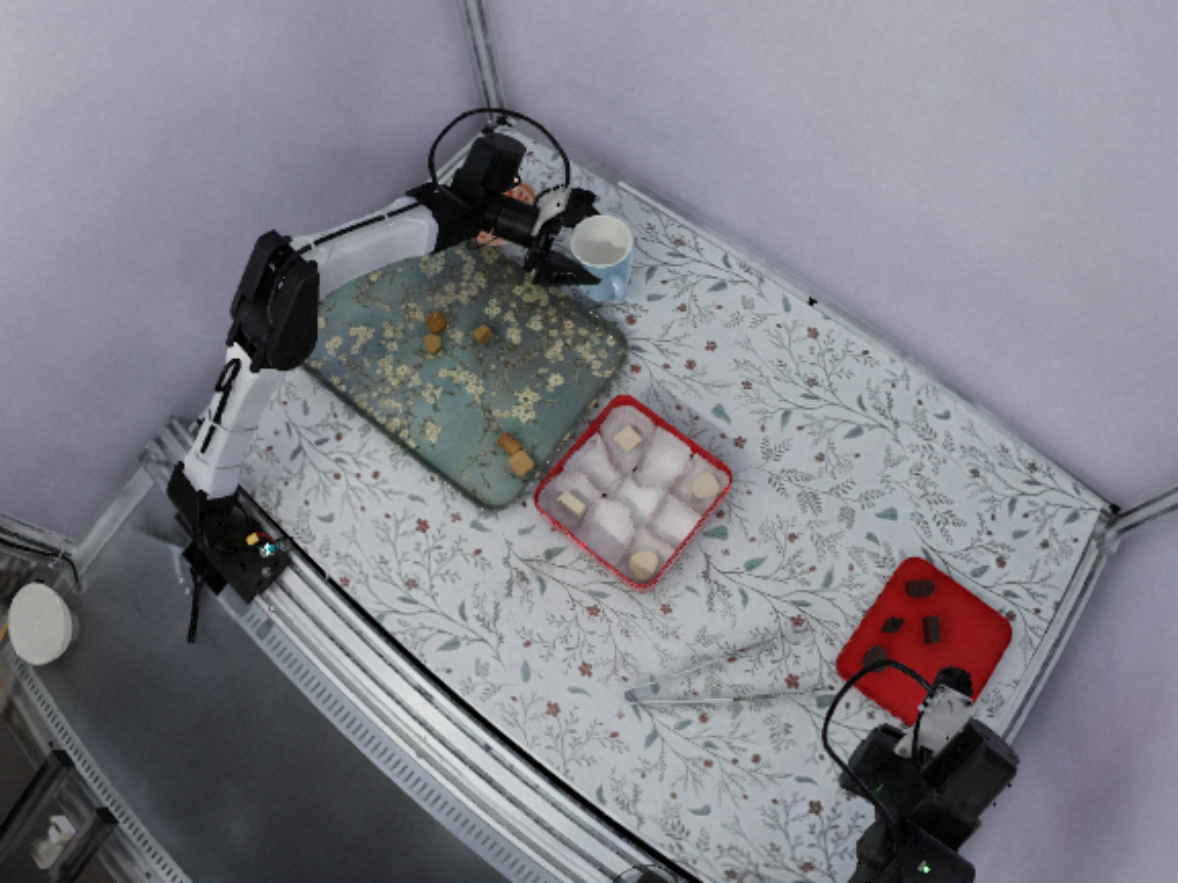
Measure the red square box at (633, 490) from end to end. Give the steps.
True span ≈ 19.5 cm
Edges: (584, 553), (680, 431)
Span in pixels = sqrt((680 - 584)^2 + (553 - 431)^2) = 155 px
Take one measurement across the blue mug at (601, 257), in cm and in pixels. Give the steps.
True span ≈ 11.7 cm
Edges: (601, 215), (601, 300)
Span in pixels = 300 - 215 = 85 px
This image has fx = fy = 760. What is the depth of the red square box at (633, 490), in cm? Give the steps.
Distance from the camera = focal length * true span / span in pixels = 760 * 19.5 / 155 = 95.6 cm
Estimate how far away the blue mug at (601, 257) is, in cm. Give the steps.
Distance from the camera = focal length * true span / span in pixels = 760 * 11.7 / 85 = 104.6 cm
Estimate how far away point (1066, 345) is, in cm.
79.8
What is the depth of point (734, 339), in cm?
104.1
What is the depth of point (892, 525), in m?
0.929
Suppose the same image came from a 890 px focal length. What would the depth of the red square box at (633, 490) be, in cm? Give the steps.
Distance from the camera = focal length * true span / span in pixels = 890 * 19.5 / 155 = 112.0 cm
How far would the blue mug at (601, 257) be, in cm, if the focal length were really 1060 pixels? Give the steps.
Distance from the camera = focal length * true span / span in pixels = 1060 * 11.7 / 85 = 145.9 cm
